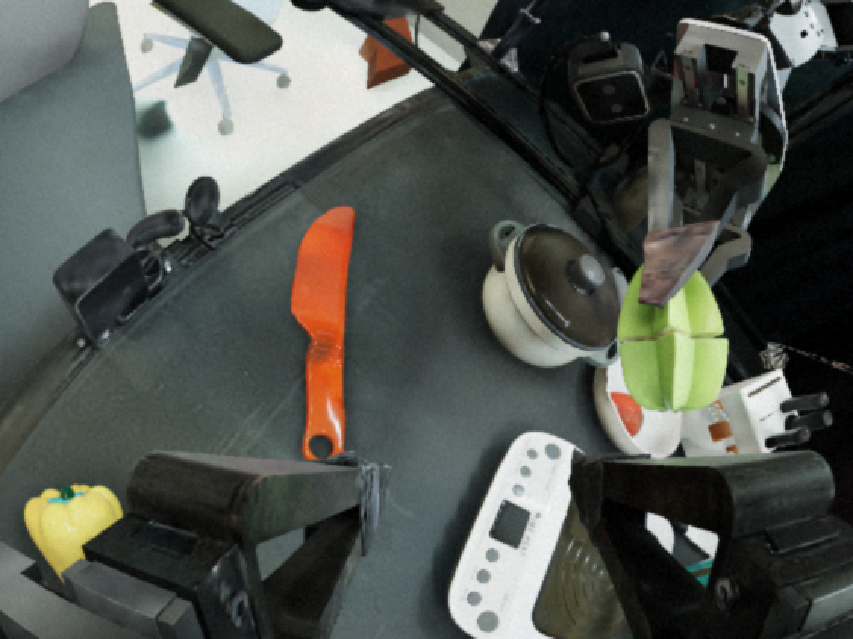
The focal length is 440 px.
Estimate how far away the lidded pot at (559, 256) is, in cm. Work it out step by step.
Physical size: about 11.3 cm
Edges: (522, 231), (612, 343)
Size in pixels = sqrt((612 - 522)^2 + (343 - 231)^2) = 144 px
Distance = focal length * physical size / size in pixels = 440 * 11.3 / 144 = 34.5 cm
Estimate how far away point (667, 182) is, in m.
0.16
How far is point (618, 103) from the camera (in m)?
0.24
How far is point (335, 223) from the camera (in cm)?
30.9
